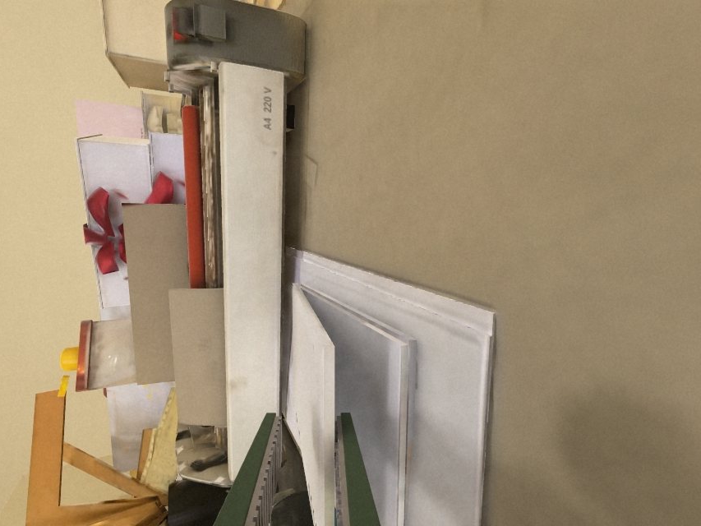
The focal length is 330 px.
Q: How much farther from the viewer is the white booklet at pixel 319,482 than the spot at 547,62? [cm]
A: 5.6 cm.
Q: How much farther from the viewer is the spot at 318,103 than the spot at 624,126? [cm]
A: 16.2 cm.
Q: How much farther from the viewer is the spot at 268,494 than the spot at 595,109? [cm]
A: 3.3 cm.
Q: What's the camera depth reading for the spot at 639,418? [cm]
A: 8.4 cm.
Q: So how far is the spot at 318,103 from the white booklet at pixel 319,482? [cm]
A: 23.9 cm.
